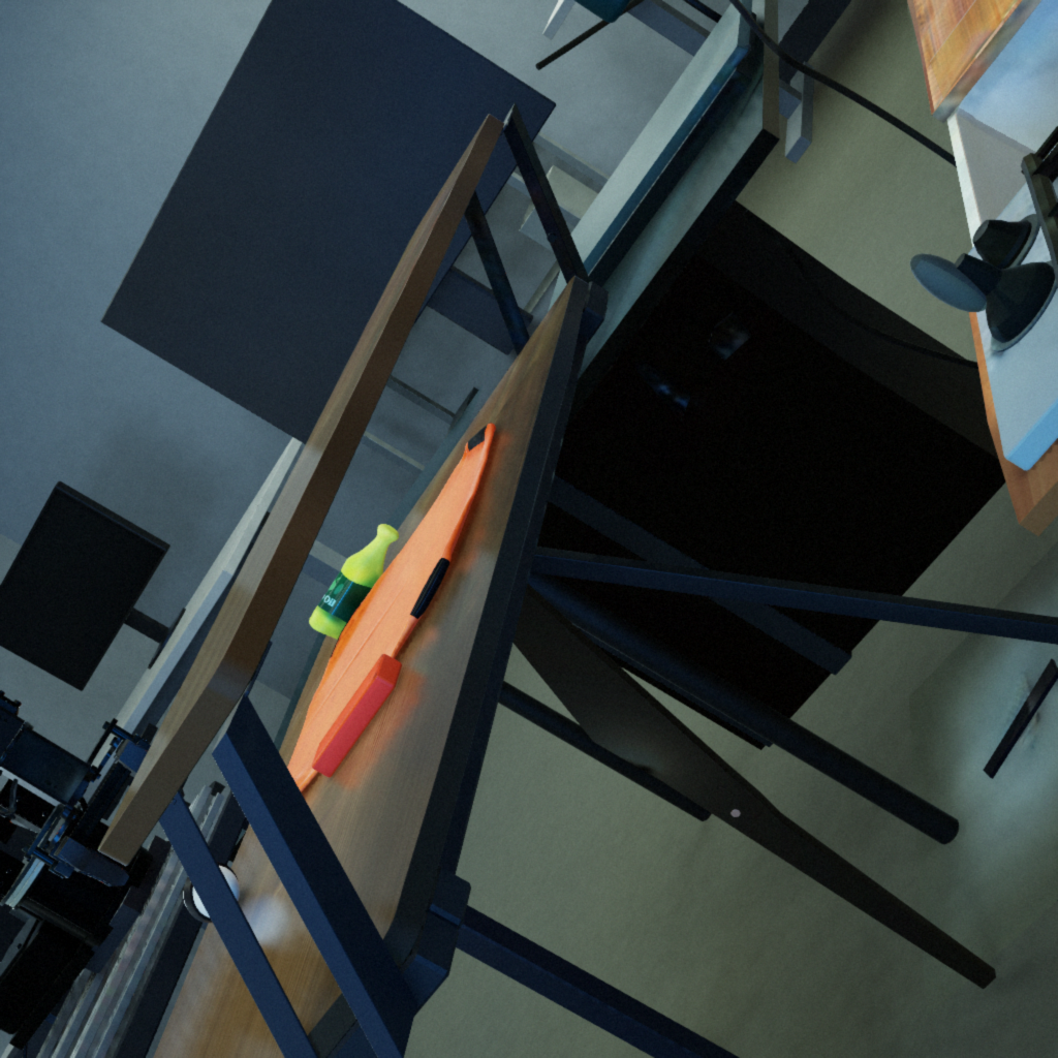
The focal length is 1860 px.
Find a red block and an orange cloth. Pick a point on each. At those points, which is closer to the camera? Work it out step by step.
Red block: pixel (344, 734), depth ≈ 118.9 cm
Orange cloth: pixel (374, 632), depth ≈ 138.8 cm
Depths: 118.9 < 138.8
Closer to the camera: red block
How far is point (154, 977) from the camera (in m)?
1.385
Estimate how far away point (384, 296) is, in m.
1.313
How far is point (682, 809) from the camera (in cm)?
274.5
